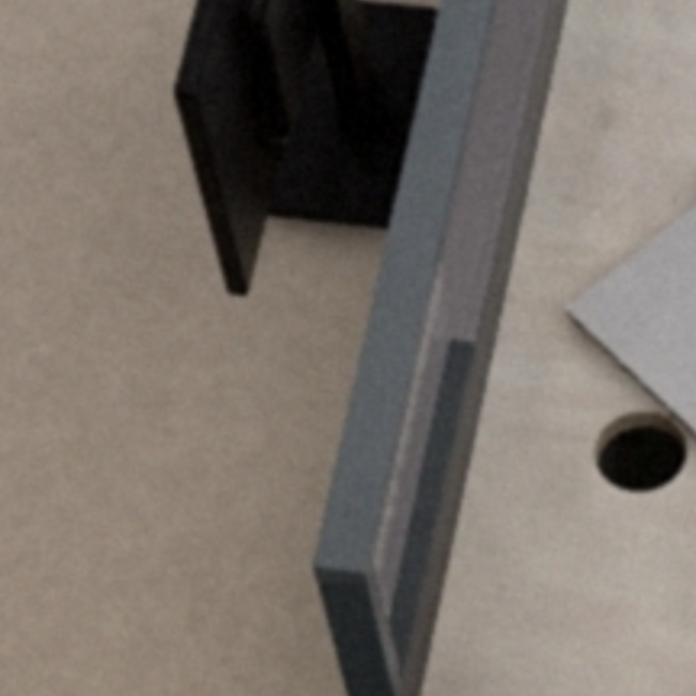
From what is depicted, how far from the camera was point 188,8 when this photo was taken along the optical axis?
4.60 m

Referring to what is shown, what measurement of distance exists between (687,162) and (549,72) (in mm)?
157

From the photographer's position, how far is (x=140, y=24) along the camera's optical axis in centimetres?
459.8

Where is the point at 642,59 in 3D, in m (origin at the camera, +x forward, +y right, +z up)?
(4.509, 0.270, 0.264)

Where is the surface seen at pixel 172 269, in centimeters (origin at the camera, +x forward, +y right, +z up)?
(445.4, -15.8, 7.1)

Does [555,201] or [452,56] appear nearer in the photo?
[452,56]

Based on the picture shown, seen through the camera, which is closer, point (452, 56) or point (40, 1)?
point (452, 56)

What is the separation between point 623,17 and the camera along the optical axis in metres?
4.54

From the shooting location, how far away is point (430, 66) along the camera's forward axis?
4.12 m

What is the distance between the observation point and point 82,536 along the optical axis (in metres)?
4.32

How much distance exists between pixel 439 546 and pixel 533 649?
11.8cm

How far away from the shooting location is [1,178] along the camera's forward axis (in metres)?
4.53

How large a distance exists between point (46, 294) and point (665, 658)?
2.223 feet

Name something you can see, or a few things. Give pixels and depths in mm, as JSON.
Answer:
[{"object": "screen", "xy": [265, 101], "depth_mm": 4238}]

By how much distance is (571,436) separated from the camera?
169.86 inches

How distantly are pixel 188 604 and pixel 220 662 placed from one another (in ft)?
0.21

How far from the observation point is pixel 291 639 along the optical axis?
4.25m
